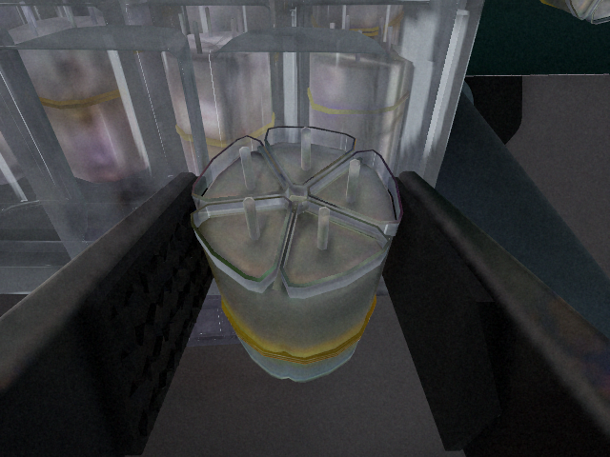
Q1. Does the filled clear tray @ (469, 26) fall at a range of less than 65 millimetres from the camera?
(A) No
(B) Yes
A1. A

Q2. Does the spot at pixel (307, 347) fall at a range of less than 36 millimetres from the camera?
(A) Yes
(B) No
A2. B

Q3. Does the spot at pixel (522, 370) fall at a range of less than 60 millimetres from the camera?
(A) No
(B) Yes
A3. B

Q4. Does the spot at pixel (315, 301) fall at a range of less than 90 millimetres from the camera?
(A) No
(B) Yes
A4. B

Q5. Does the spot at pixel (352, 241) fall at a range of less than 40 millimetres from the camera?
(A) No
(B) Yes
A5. A

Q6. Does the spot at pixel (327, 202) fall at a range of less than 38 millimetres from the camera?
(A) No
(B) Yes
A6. A

